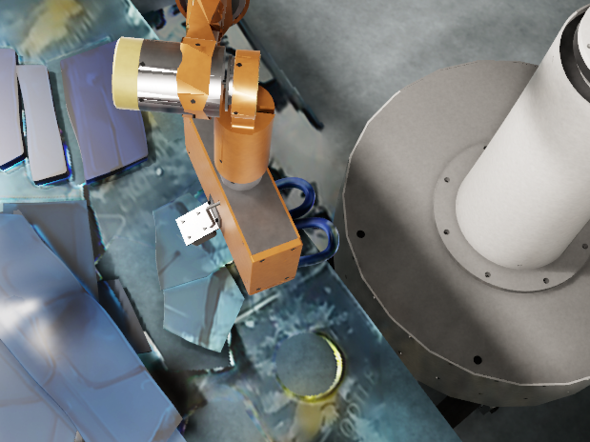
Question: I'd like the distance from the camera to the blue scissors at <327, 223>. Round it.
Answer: 89 cm from the camera.

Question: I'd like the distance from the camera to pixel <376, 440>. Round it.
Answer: 81 cm from the camera.

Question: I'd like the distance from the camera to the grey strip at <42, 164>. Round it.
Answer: 89 cm from the camera.

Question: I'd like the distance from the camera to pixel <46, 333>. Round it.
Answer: 74 cm from the camera.

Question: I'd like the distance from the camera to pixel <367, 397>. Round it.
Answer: 83 cm from the camera.

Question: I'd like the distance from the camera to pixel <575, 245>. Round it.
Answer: 134 cm from the camera.

